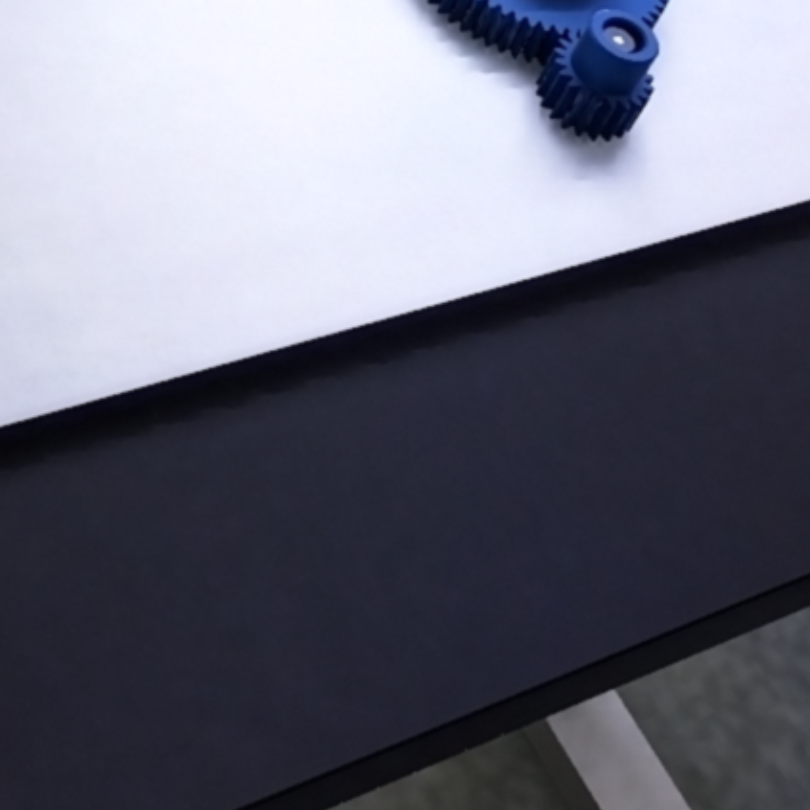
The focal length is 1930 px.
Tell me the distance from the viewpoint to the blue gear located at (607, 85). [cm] Around 39.9 centimeters
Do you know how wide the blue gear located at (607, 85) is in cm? Around 2.2 centimeters
